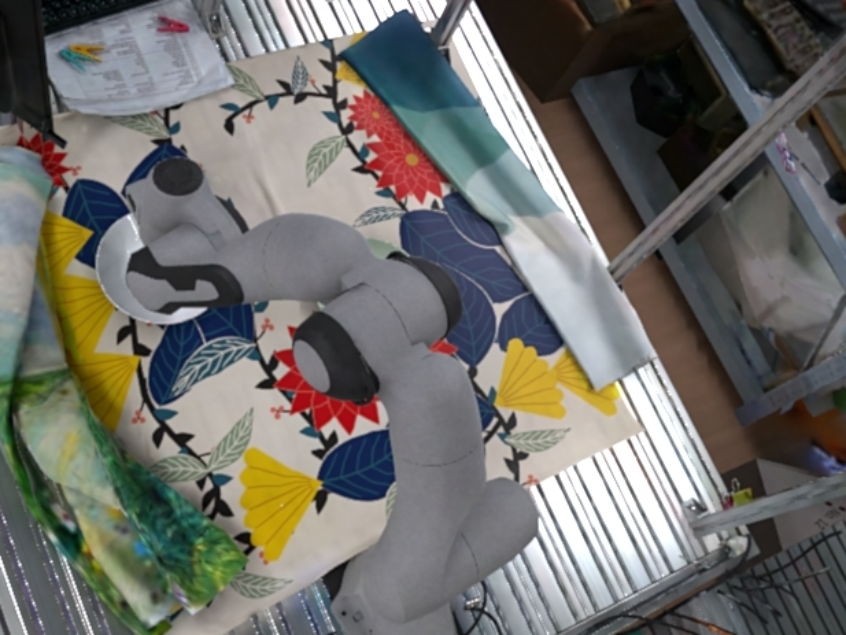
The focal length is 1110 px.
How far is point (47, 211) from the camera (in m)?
1.775
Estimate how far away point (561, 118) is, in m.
3.150
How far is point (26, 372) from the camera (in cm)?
162.6
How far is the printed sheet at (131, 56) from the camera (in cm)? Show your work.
True span ~ 28.6 cm
Endpoints: (52, 79), (207, 35)
Span in pixels = sqrt((207 - 52)**2 + (79 - 35)**2) = 161 px
Depth = focal length * true span / span in pixels = 1110 * 28.6 / 161 = 197.2 cm
